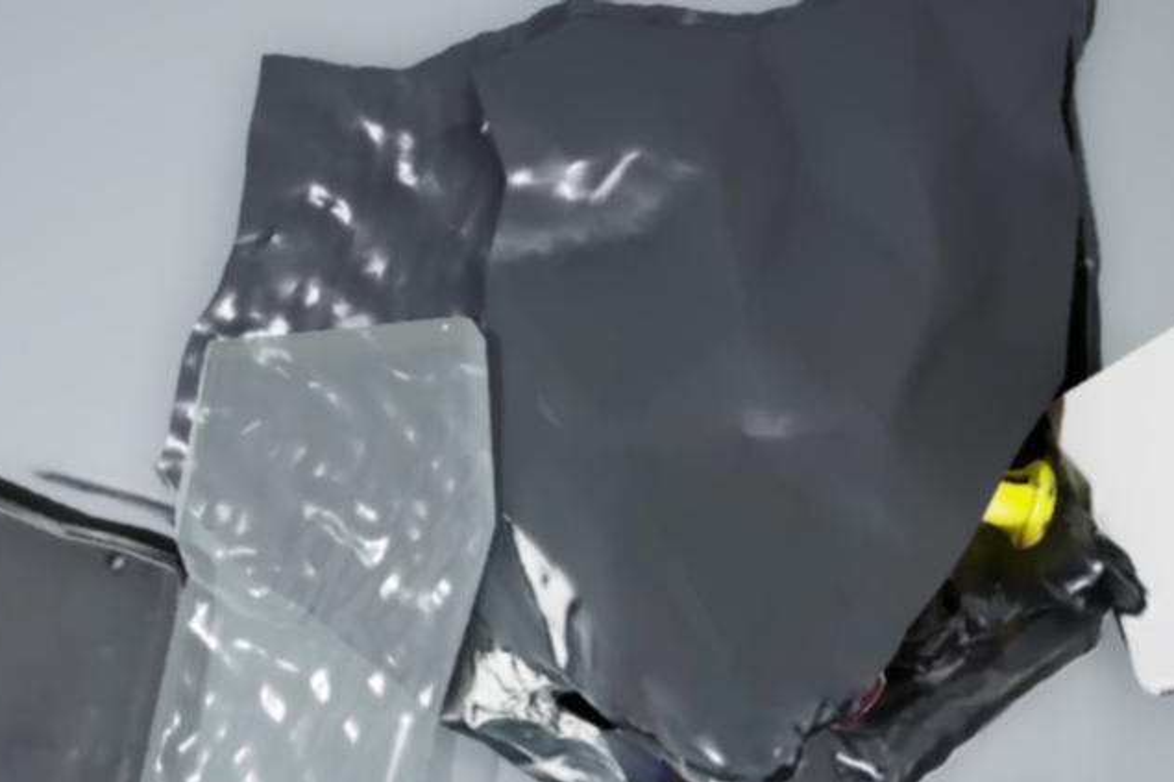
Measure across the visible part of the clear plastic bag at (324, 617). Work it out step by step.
True size ≈ 4.8 cm
Opposite edges: (184, 587), (460, 647)
Size in pixels = √((460 − 184)² + (647 − 587)²) = 282 px
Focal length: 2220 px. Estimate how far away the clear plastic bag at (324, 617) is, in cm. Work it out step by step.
Depth = focal length × true size ÷ size in pixels = 2220 × 4.8 ÷ 282 = 37.8 cm
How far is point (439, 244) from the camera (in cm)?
40.6
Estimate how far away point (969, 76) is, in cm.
41.4
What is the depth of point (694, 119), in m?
0.400
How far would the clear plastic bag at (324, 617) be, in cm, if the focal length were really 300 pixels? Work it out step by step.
Depth = focal length × true size ÷ size in pixels = 300 × 4.8 ÷ 282 = 5.1 cm
